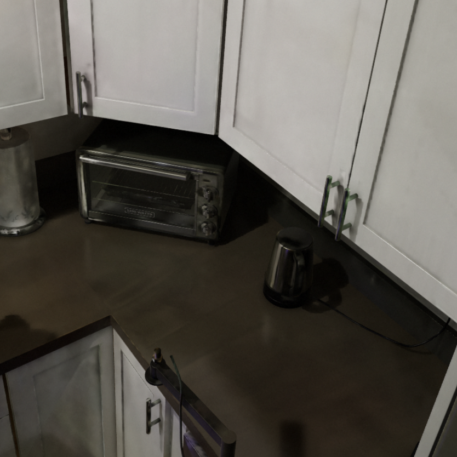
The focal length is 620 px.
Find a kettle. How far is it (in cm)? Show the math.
Position in the image: (287, 253)
Edge pixels: (284, 293), (302, 228)
Span in pixels = √((302 - 284)² + (293 - 228)²) = 67 px
True span ≈ 18.5 cm
Distance = focal length × true span / span in pixels = 620 × 18.5 / 67 = 171.2 cm
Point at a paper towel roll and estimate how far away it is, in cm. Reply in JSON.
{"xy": [13, 197], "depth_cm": 179.5}
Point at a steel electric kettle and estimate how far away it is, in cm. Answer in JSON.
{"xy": [289, 302], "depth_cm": 172.6}
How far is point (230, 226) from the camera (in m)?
2.017
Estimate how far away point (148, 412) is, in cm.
153.1
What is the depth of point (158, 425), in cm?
160.9
